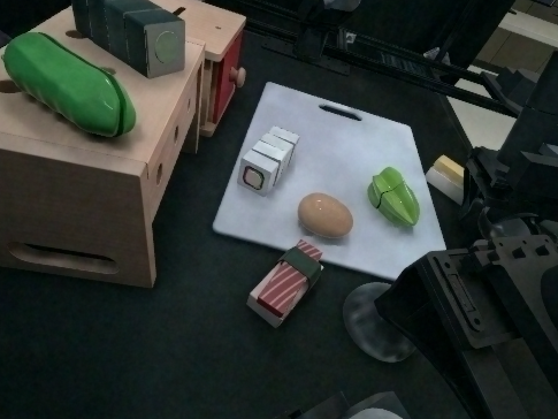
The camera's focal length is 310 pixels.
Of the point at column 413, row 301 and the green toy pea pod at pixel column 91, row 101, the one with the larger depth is the point at column 413, row 301.
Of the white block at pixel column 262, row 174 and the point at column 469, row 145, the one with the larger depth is the point at column 469, row 145.
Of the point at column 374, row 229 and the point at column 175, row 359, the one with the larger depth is the point at column 374, row 229.
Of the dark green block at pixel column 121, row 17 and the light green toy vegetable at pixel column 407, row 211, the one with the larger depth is the light green toy vegetable.
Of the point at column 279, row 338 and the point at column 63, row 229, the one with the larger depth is the point at column 279, row 338.
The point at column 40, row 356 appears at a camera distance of 21 centimetres.
